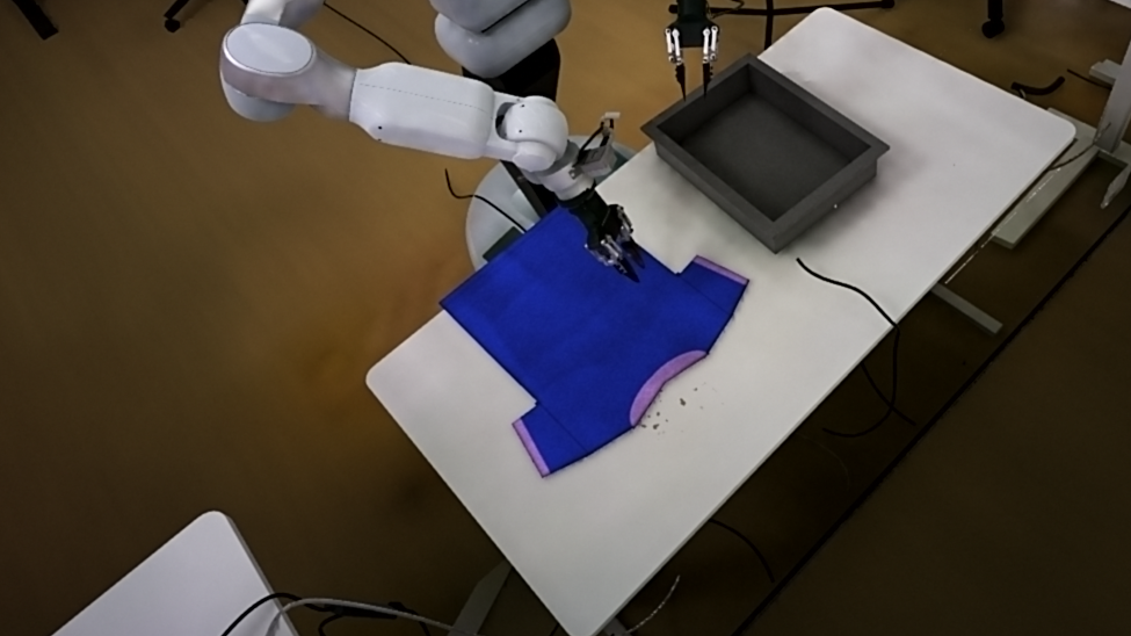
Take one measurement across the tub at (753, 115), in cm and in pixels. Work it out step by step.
True size ~ 27.5 cm
Edge pixels: (714, 203), (808, 91)
Size in the image = sqrt((808 - 714)**2 + (203 - 91)**2) = 146 px
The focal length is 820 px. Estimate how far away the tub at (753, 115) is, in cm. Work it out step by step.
Depth = focal length * true size / size in the image = 820 * 27.5 / 146 = 154.5 cm
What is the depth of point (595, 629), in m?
1.096
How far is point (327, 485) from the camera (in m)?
2.097
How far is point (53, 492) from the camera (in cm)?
221.1
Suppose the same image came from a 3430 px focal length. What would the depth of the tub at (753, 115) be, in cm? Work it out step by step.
Depth = focal length * true size / size in the image = 3430 * 27.5 / 146 = 646.1 cm
